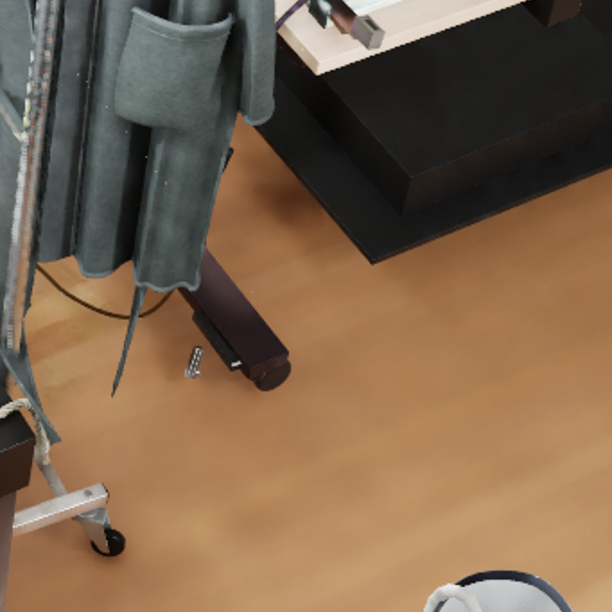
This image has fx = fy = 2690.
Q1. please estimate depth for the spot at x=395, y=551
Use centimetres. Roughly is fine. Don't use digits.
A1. three hundred ninety-one centimetres

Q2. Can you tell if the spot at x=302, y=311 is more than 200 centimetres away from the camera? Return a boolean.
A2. true

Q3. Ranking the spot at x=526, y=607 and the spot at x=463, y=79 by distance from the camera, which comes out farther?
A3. the spot at x=463, y=79

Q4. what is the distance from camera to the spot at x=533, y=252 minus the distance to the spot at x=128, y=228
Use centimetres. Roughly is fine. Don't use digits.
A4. one hundred eleven centimetres

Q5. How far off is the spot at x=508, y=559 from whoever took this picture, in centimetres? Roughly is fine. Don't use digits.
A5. three hundred ninety-four centimetres

